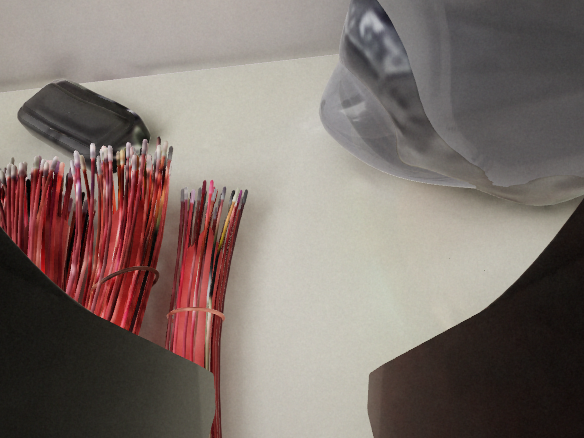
- please estimate depth for the spot at pixel [563, 179]
I need it in m. Round it.
- Roughly 0.18 m
- Estimate, in the real 3D scene, the distance from the spot at pixel [182, 349] to the spot at pixel [528, 350]. I need it in m. Round it.
- Roughly 0.16 m
- Camera distance of the spot at pixel [27, 248]? I need it in m. Round it.
- Roughly 0.19 m
- Checking: how far is the spot at pixel [400, 54] from my camera right now? I need it in m. Round it.
- Roughly 0.17 m
- Depth comparison between the spot at pixel [49, 203] and the spot at pixel [528, 350]: which is farther?
- The spot at pixel [49, 203]
- If you measured straight from the spot at pixel [43, 88] to the spot at pixel [563, 179] with a ruler, what would you get? I need it in m. Round it.
- Roughly 0.35 m
- The spot at pixel [182, 349] is how far from the camera? I need it in m. Round it.
- Roughly 0.17 m
